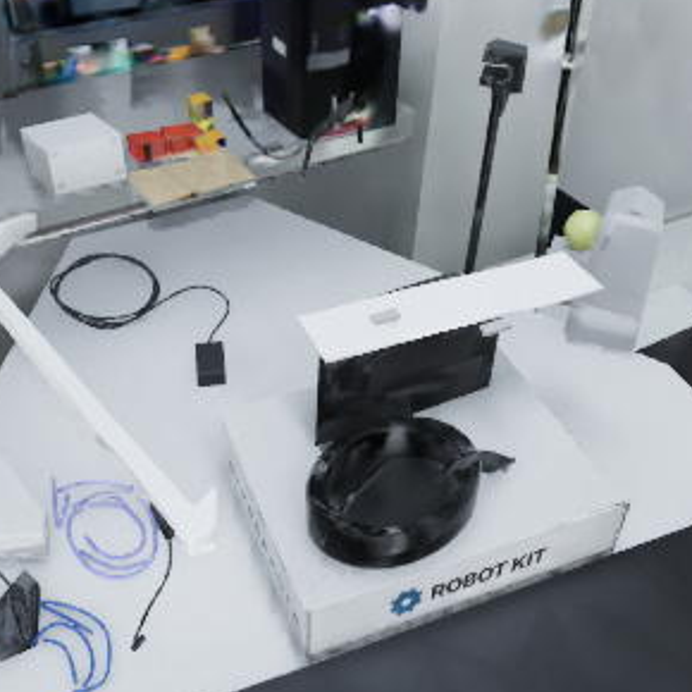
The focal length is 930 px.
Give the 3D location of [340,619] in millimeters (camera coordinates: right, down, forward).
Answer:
(-7, 303, 1039)

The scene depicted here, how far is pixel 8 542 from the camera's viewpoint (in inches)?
44.96

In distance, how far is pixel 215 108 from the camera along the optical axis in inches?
79.82

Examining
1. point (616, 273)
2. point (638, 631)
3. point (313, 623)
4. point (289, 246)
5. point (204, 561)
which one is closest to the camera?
point (313, 623)

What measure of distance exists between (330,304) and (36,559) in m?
0.65

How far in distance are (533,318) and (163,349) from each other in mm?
621

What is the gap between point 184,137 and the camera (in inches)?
71.69

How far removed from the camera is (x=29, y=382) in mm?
1419

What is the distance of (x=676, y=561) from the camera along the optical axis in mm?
1175

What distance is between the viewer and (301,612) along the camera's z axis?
1041mm

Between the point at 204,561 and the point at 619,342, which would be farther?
the point at 619,342

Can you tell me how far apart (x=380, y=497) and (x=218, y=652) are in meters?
0.26

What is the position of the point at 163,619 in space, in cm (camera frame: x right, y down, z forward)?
(-21.8, 32.5, 111.3)

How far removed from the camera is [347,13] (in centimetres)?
178.6

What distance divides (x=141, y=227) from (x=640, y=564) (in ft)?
3.54

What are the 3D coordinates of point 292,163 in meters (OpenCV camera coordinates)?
(-0.114, -0.386, 1.950)

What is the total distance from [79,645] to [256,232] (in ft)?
2.92

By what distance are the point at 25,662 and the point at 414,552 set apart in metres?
0.46

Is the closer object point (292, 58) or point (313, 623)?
point (313, 623)

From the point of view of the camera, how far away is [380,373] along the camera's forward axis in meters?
1.14

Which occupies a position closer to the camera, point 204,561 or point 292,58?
point 204,561

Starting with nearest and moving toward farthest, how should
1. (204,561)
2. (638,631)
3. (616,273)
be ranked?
(638,631)
(204,561)
(616,273)

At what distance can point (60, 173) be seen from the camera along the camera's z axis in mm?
1708
